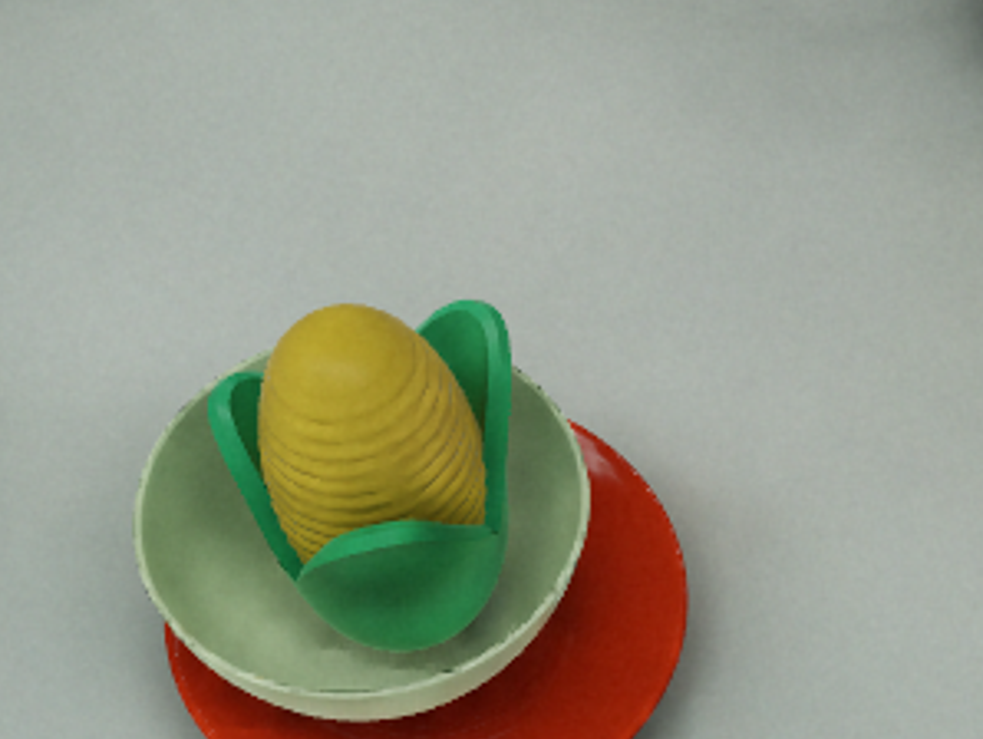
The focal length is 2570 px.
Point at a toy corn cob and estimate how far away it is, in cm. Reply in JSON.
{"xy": [407, 519], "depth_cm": 44.1}
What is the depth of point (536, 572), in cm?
47.6
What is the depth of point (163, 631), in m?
0.499
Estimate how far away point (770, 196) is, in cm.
55.6
